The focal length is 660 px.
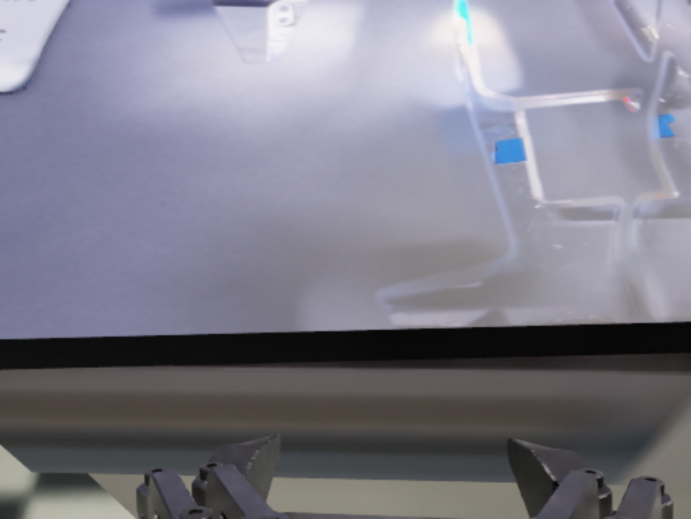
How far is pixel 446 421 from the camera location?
311mm

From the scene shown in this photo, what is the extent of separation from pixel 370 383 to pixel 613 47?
0.219 m

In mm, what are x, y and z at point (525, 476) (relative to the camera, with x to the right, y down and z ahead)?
(55, 66, 199)

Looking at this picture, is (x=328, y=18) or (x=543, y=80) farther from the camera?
(x=328, y=18)

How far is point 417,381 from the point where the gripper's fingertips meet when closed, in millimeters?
49

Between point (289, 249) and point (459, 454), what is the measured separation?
153mm

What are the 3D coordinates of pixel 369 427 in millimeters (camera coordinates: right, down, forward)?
(12, 82, 321)

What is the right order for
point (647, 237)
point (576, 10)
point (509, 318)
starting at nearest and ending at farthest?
point (509, 318) → point (647, 237) → point (576, 10)

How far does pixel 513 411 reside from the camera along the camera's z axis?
300mm

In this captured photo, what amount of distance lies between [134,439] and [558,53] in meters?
0.301

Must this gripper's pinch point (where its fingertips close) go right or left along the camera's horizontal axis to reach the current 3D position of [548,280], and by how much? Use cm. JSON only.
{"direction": "right", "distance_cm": 6.4}

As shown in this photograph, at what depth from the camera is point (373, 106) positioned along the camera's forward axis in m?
0.325

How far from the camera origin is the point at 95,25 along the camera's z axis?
375 mm

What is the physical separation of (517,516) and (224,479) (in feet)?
1.379

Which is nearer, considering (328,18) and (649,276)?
(649,276)

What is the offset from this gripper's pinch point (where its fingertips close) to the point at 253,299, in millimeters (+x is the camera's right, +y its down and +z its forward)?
(-53, -49, 25)

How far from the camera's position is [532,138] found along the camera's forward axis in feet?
1.008

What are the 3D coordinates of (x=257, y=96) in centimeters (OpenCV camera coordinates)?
(-4.5, -8.2, 33.2)

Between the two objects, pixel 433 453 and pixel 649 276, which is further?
pixel 433 453

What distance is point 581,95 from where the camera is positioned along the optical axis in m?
0.324

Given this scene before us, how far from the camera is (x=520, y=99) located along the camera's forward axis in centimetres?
32.4

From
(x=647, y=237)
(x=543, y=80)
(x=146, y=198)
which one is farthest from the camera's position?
(x=543, y=80)

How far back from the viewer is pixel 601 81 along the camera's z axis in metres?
0.329

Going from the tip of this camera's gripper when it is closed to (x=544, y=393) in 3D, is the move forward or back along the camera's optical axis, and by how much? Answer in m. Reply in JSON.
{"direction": "forward", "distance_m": 0.051}

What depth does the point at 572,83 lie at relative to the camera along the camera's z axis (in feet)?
1.081

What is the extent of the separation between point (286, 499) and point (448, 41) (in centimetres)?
34.2

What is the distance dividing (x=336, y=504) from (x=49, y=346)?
0.304 meters
